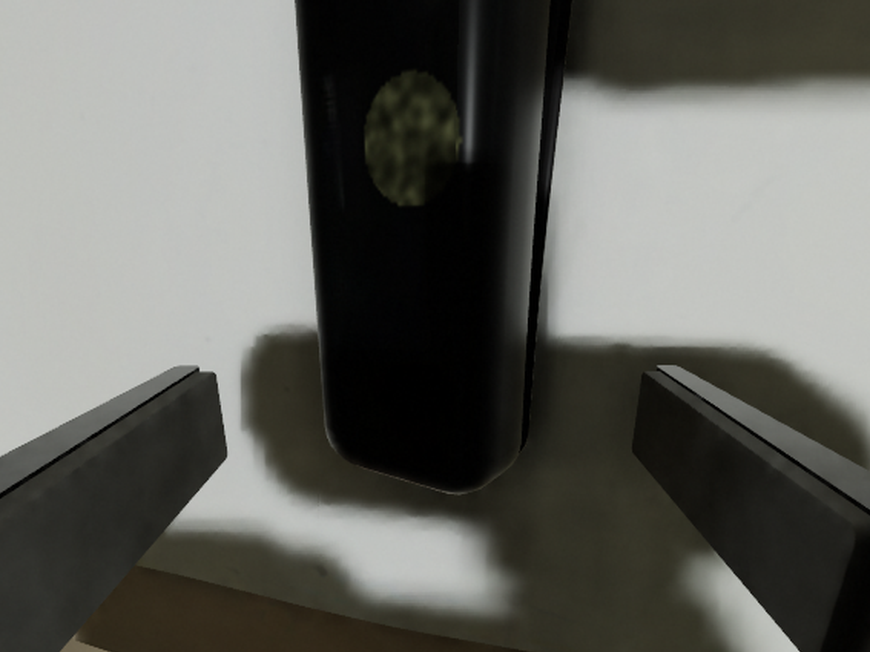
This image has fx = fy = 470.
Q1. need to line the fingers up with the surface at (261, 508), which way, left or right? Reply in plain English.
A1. Looks like left.

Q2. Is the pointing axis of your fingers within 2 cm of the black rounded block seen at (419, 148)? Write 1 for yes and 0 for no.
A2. 0

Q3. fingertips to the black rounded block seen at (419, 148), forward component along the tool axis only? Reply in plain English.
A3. It's 1.2 cm.

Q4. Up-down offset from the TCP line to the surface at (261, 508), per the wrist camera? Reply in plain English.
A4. Shift 6.5 cm down to line up.

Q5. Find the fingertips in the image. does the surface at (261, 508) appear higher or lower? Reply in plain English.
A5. The surface at (261, 508) is lower in the image.

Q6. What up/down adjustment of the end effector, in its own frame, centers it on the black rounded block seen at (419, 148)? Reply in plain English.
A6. Move the gripper 4.8 cm up.

